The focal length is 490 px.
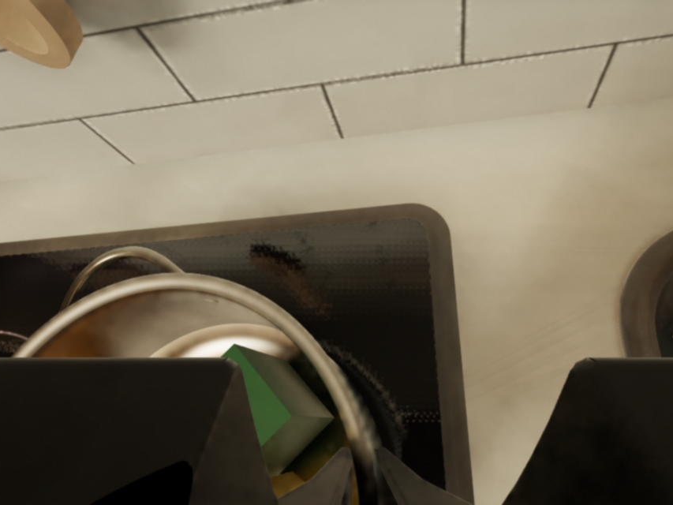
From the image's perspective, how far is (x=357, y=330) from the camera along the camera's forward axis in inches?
7.07

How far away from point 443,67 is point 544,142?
0.053 m

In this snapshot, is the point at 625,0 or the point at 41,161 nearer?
the point at 625,0

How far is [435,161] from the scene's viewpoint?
0.650 feet

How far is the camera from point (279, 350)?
0.177m

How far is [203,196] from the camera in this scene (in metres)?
0.218

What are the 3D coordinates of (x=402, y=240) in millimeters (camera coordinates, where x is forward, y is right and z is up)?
(187, 25, 5)

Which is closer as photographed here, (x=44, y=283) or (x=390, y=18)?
(x=390, y=18)

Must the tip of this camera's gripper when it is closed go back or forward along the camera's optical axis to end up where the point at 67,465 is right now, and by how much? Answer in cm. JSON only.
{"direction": "back", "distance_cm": 10.9}

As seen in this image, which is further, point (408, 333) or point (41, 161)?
point (41, 161)

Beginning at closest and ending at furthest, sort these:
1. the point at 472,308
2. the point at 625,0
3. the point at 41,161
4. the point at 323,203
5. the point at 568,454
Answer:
the point at 568,454 < the point at 625,0 < the point at 472,308 < the point at 323,203 < the point at 41,161

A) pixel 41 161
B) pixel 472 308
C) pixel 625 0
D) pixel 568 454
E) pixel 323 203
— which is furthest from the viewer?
pixel 41 161

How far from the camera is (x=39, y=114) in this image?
19.6 cm

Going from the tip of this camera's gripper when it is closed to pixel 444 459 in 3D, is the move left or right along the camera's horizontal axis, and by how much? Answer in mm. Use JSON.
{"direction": "right", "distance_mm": 29}

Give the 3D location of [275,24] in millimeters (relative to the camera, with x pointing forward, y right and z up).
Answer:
(152, -18, 70)

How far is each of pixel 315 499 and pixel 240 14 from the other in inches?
5.27

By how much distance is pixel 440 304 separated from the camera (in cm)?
17.6

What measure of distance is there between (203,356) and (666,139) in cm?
19.0

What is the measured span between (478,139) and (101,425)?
7.80 inches

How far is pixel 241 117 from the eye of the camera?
198 millimetres

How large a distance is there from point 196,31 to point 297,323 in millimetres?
98

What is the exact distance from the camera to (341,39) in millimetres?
157

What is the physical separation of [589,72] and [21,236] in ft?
0.816

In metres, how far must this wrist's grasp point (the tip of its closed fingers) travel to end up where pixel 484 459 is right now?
0.056

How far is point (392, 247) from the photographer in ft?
0.613

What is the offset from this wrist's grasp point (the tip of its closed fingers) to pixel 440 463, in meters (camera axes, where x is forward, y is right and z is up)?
(0.034, 0.027, -0.016)

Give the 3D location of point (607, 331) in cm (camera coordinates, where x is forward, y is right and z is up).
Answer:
(16.3, 9.1, -2.6)
